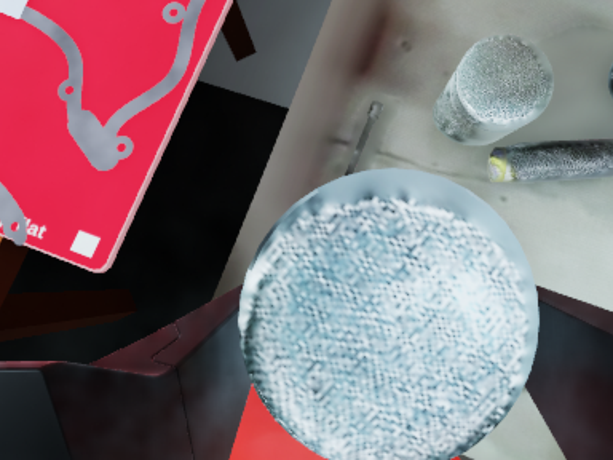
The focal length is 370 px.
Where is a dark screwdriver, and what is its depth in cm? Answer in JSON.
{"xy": [610, 163], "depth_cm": 24.5}
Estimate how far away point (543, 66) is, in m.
0.218
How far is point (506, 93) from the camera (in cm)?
21.6
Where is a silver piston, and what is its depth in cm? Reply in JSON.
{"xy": [414, 265], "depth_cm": 7.4}
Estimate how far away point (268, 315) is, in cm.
7.5
